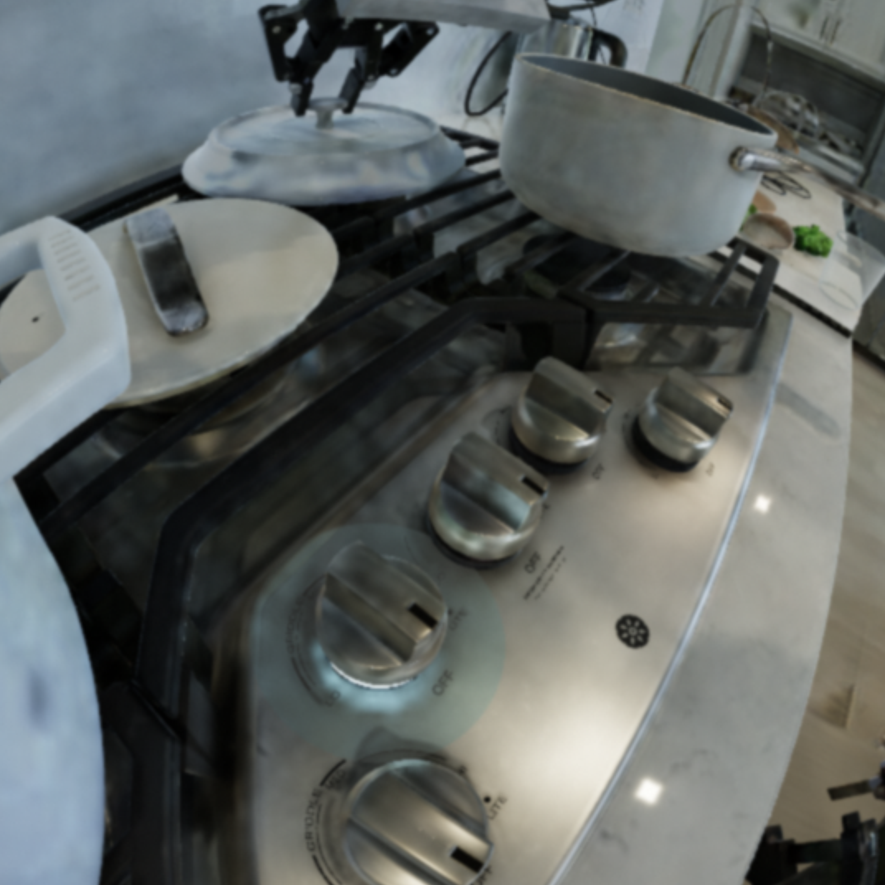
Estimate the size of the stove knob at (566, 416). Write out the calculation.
Actual span ≈ 4.2 cm
Endpoints: (520, 393), (604, 435)
Apparent span = √((604 - 520)² + (435 - 393)²) = 94 px
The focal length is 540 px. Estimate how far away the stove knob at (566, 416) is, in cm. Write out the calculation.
Depth = focal length · actual span / apparent span = 540 · 4.2 / 94 = 24.1 cm
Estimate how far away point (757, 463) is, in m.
0.29
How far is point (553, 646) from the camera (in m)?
0.19
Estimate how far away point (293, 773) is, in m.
0.14
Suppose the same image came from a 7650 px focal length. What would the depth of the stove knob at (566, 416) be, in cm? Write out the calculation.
Depth = focal length · actual span / apparent span = 7650 · 4.2 / 94 = 341.8 cm
